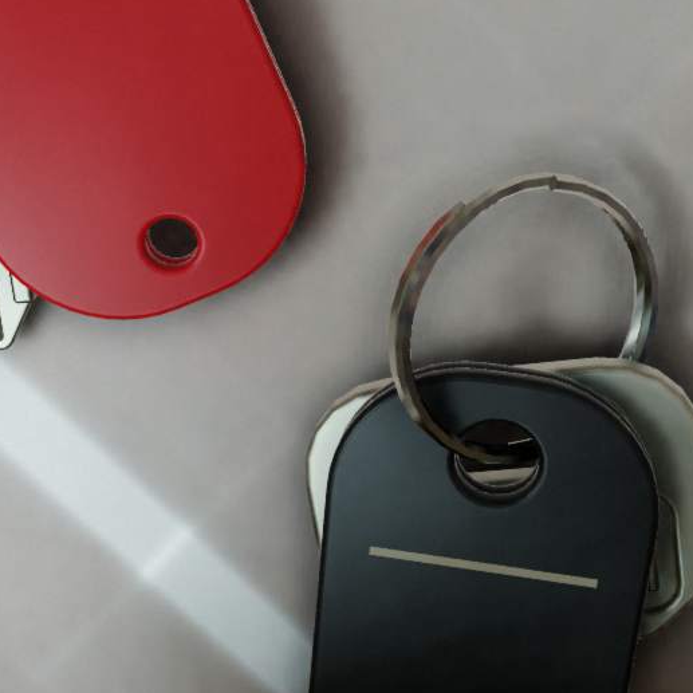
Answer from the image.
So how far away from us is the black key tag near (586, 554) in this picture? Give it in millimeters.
75 millimeters.

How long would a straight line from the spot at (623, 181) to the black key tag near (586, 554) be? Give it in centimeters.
2.5 centimeters.

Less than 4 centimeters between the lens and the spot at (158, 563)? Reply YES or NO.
NO.

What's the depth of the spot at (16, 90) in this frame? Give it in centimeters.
7.2 centimeters.

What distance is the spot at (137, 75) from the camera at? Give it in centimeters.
7.2 centimeters.

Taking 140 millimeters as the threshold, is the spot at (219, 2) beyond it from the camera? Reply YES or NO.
NO.

